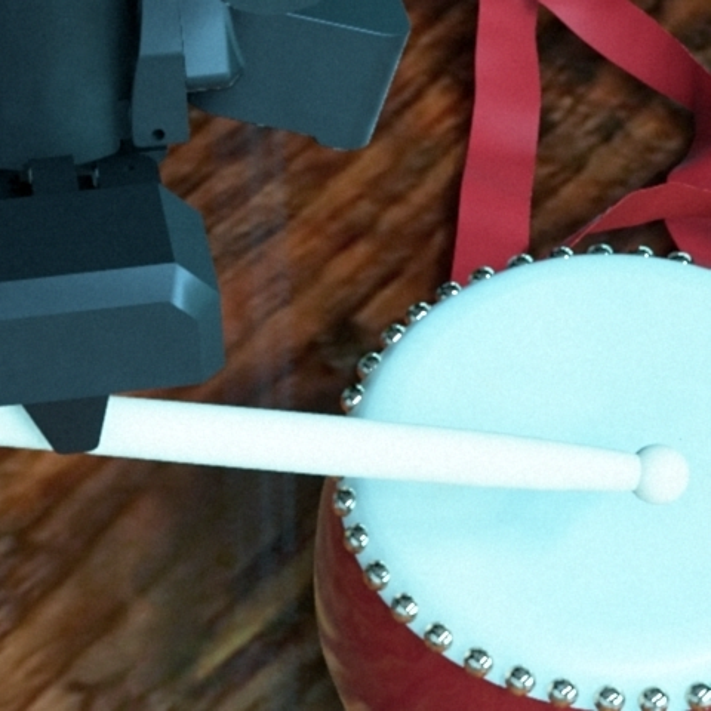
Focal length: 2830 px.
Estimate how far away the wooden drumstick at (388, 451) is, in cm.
71.9
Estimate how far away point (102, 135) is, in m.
0.64
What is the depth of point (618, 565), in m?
0.78
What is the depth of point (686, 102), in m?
1.05
